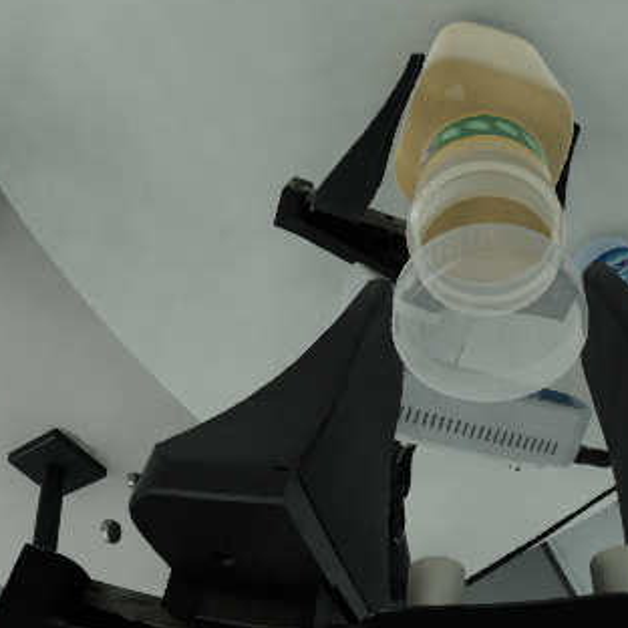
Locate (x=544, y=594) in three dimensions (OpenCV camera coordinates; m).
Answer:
(0.364, 0.518, 0.831)

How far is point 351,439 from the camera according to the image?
0.080 meters

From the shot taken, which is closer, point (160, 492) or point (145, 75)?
point (160, 492)

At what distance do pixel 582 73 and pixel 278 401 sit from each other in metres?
0.317

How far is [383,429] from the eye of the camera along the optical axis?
0.336 feet

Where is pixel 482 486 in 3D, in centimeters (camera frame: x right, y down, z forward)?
(16.9, 18.9, 54.9)

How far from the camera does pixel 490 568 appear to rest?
302 millimetres

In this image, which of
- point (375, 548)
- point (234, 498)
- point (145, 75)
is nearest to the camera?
point (234, 498)

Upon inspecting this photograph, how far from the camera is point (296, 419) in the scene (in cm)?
7.0

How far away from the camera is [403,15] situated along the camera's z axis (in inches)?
10.34

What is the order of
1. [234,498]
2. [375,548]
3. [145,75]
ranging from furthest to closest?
1. [145,75]
2. [375,548]
3. [234,498]

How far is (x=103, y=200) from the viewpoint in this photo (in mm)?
312

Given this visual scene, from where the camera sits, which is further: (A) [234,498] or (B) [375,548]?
(B) [375,548]

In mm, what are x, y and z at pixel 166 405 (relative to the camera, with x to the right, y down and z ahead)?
(-132, 81, 470)

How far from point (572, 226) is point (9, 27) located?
0.393 meters

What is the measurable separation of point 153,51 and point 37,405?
0.333m

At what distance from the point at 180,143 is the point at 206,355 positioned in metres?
0.153

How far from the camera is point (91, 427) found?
0.478 meters

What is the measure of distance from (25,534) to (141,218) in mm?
481

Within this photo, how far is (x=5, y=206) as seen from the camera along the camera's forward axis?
13.63 inches

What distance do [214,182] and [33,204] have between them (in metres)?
0.118

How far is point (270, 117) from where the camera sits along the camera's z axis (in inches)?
11.54
